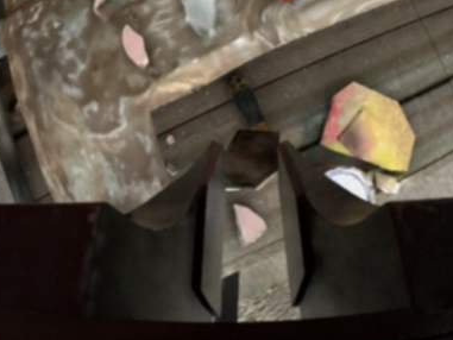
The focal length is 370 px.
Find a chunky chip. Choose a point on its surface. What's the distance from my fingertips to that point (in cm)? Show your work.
Where the fingertips would meet: at (248, 139), depth ≈ 14.4 cm
Chunky chip: at (259, 158), depth ≈ 14.7 cm
Ahead = object depth - fingertip depth = 14.7 - 14.4 = 0.3 cm
Right of the fingertips ≈ 0.4 cm
Down from the fingertips ≈ 0.8 cm
Straight-line distance = √(ahead² + right² + down²) = √(0.3² + 0.4² + 0.8²) = 0.9 cm
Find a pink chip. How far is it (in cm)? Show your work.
Position in the image: (252, 232)
Edge pixels: (236, 225), (264, 221)
Size in pixels = √((264 - 236)² + (225 - 221)²) = 28 px
Real size ≈ 3.5 cm
Distance from the camera = focal length · real size / size in pixels = 370 · 3.5 / 28 = 46.2 cm
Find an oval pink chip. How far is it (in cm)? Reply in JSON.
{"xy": [131, 48], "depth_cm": 21.8}
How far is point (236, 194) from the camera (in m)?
0.45
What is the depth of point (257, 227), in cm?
44.2
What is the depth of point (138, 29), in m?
0.22
